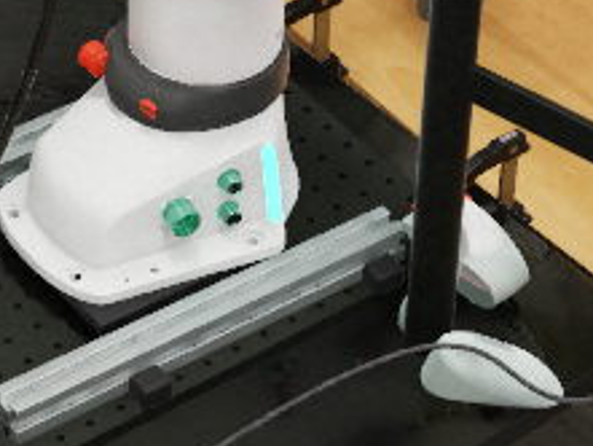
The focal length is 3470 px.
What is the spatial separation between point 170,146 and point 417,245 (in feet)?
0.615

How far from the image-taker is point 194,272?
248.8 cm

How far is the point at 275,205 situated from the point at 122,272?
123 millimetres

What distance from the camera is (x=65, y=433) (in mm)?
2421

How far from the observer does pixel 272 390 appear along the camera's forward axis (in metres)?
2.476

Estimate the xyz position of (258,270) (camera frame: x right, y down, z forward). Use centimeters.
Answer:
(-2.7, 3.4, 250.2)

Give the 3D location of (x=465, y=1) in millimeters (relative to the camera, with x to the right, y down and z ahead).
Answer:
(111, -146, 2285)

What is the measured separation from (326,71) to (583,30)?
0.853 ft

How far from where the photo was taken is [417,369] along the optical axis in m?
2.497

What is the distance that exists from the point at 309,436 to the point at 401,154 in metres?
0.312

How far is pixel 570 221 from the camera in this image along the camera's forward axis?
106.52 inches

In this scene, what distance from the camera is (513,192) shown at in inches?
104.50

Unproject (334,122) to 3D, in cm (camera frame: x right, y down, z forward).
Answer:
(2.9, -7.8, 267.6)

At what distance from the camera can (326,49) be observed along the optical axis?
9.122ft

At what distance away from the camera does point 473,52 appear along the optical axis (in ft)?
7.619

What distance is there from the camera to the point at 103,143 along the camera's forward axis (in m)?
2.463
